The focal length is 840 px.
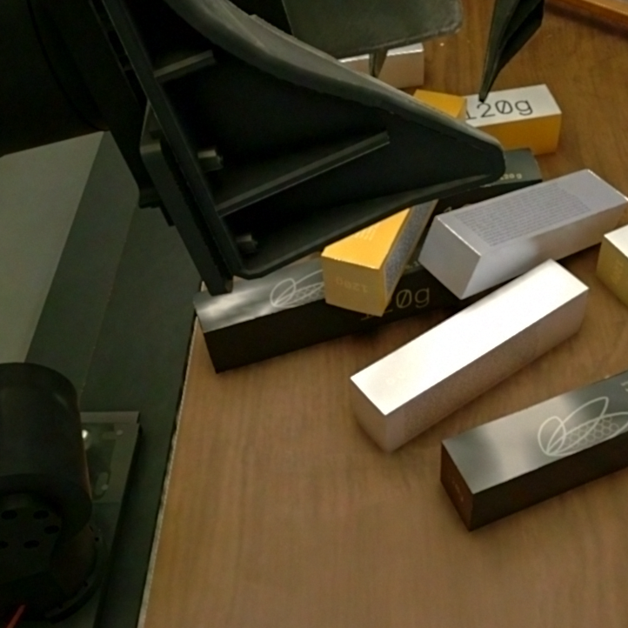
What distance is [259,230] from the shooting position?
24.0cm

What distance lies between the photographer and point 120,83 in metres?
0.22

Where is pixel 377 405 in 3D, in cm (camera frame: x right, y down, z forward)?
(3.8, 5.4, 49.6)

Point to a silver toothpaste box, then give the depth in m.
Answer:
[511,224], 0.546 m

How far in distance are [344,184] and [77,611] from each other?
326mm

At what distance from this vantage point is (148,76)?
0.618 ft

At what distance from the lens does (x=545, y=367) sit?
557 mm

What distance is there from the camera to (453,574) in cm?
46.5

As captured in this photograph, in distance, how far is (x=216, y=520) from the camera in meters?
0.50

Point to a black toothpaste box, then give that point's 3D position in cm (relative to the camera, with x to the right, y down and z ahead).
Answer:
(495, 472), at (10.0, 8.7, 45.6)

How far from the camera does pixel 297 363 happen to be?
581 mm

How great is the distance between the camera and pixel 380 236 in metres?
0.53

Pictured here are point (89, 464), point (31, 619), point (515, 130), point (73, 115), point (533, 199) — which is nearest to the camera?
point (73, 115)

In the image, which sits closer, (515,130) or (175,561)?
(175,561)

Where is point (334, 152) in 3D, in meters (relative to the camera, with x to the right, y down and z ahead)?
(0.005, -0.041, 0.219)

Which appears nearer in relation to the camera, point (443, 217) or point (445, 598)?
point (445, 598)

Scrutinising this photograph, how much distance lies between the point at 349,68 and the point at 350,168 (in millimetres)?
28

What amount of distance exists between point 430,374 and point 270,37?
0.33 m

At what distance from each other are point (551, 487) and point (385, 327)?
0.560 feet
